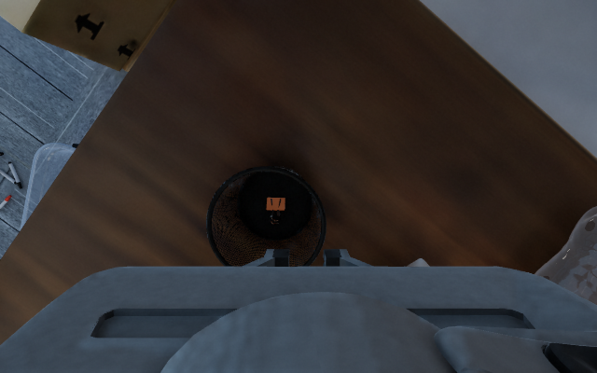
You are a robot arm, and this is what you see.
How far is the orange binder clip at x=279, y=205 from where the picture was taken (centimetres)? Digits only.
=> 31.4
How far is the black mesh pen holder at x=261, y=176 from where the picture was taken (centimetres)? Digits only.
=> 31.7
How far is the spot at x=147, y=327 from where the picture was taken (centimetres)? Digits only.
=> 9.8
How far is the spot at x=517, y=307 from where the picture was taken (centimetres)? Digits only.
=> 10.6
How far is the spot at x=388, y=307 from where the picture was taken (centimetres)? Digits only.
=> 6.3
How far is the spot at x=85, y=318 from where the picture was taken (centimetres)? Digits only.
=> 9.9
